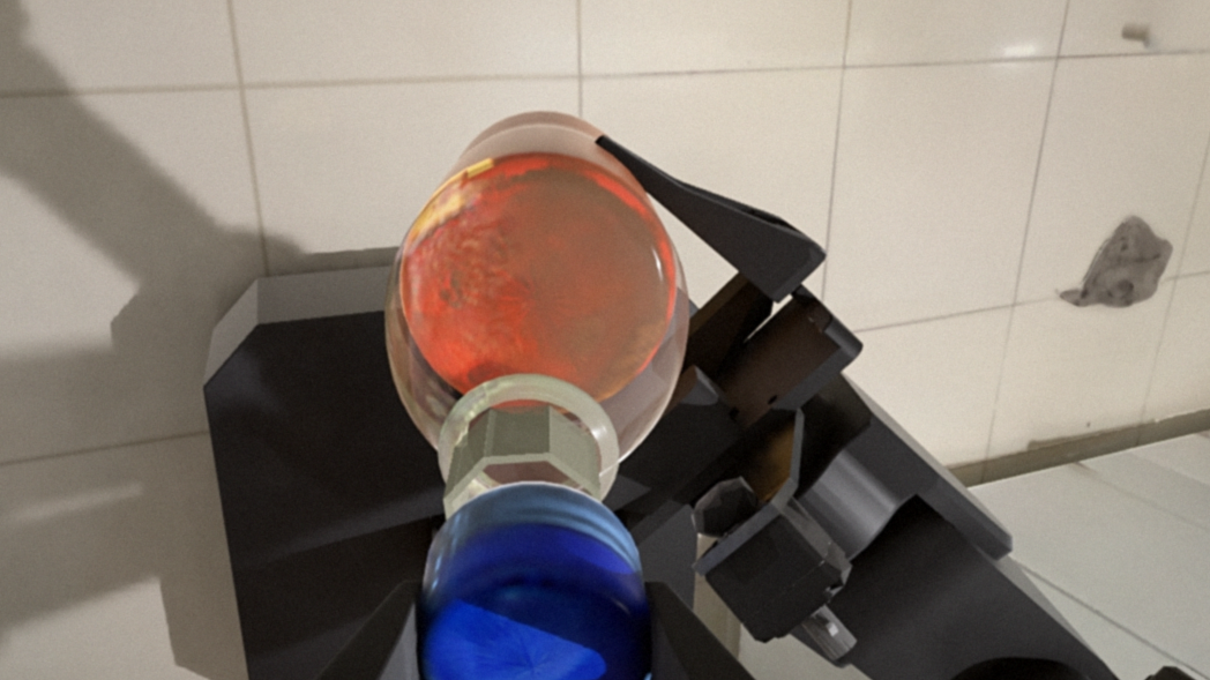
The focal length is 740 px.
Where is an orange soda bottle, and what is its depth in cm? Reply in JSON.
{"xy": [589, 351], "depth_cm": 14.3}
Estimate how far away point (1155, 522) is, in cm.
128.8
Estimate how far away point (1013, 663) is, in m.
0.251
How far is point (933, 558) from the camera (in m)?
0.241
